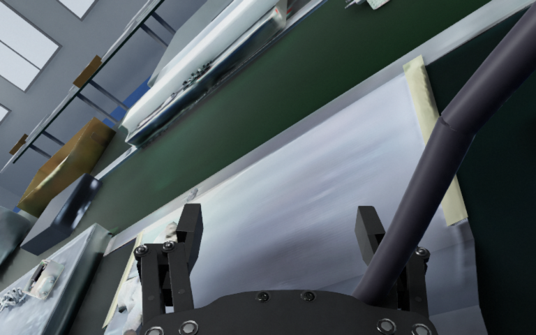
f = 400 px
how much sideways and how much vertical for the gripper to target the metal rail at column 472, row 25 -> right by 7.1 inches, then up by 1.5 inches
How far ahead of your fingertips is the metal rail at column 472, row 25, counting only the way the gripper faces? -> approximately 8.9 inches
